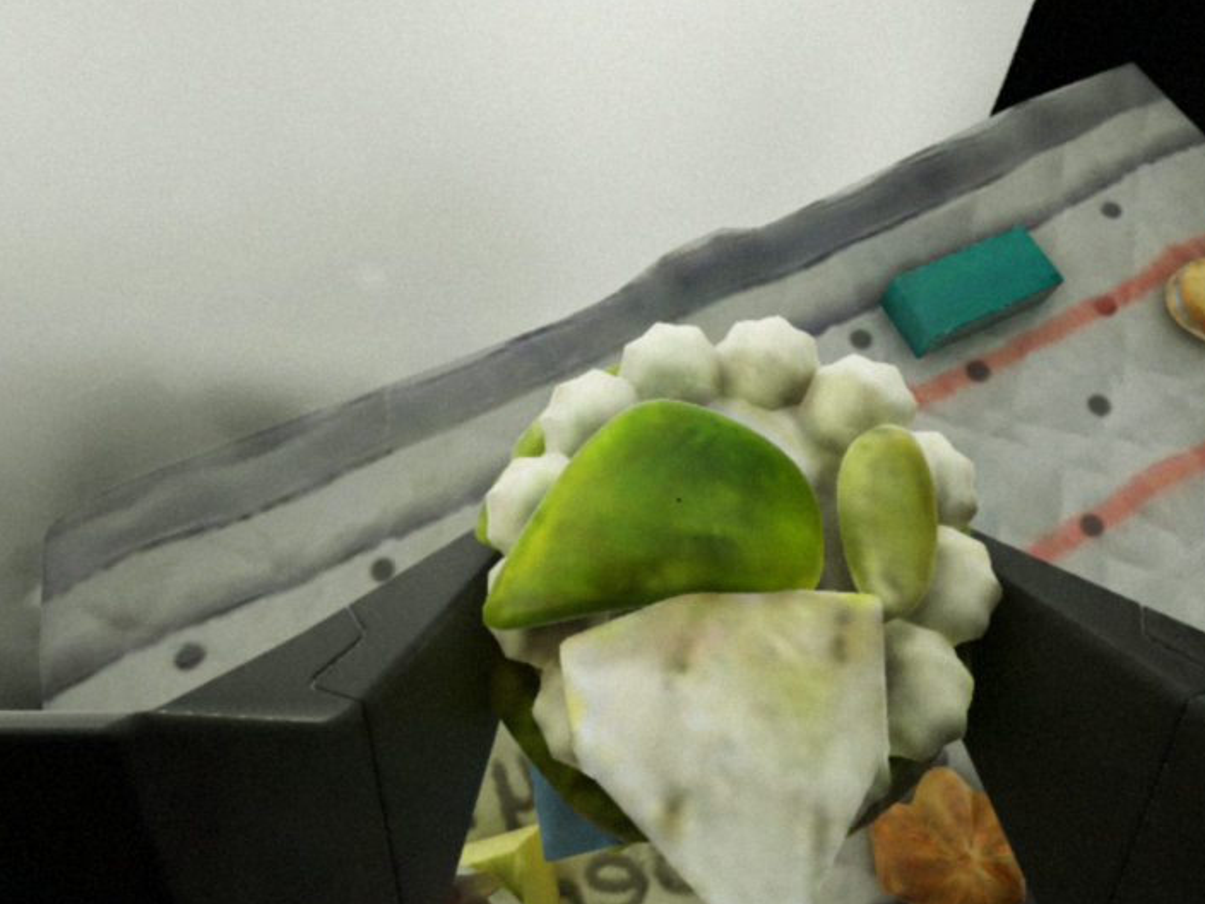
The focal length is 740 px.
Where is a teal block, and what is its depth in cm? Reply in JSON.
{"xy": [923, 310], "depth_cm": 27.1}
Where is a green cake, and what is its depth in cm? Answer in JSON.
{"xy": [735, 694], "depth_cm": 6.7}
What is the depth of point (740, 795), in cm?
6.3
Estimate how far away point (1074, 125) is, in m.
0.325
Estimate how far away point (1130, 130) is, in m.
0.324
